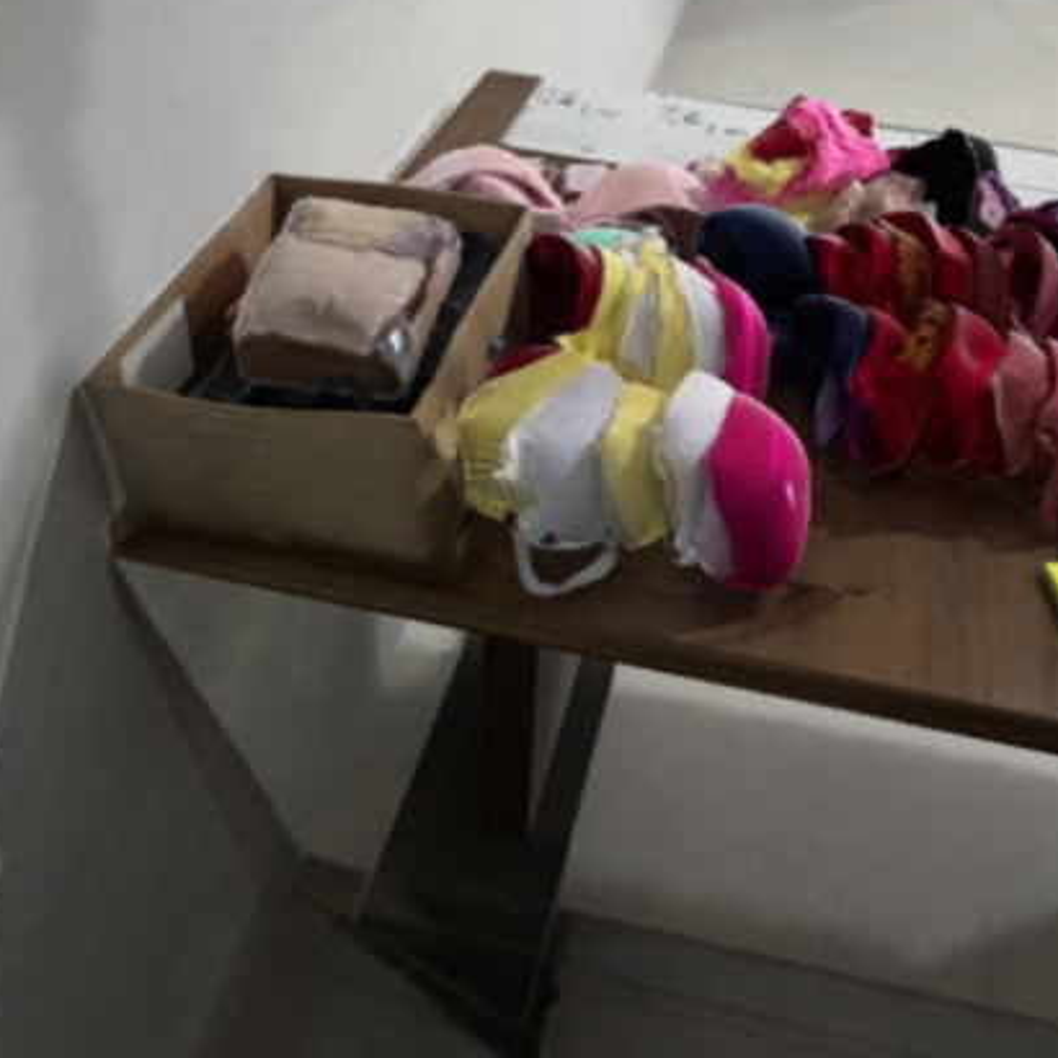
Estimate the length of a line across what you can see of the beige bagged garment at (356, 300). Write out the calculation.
Physical span ≈ 13.4 cm
Endpoints: (247, 284), (435, 313)
Apparent span = √((435 − 247)² + (313 − 284)²) = 190 px
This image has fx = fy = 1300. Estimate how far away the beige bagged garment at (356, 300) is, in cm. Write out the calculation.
Depth = focal length × physical span ÷ apparent span = 1300 × 13.4 ÷ 190 = 91.7 cm
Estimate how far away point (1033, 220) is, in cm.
109.9
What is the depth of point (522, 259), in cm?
102.6
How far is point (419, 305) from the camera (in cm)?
91.4
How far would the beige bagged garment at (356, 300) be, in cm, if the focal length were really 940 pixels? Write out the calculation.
Depth = focal length × physical span ÷ apparent span = 940 × 13.4 ÷ 190 = 66.3 cm
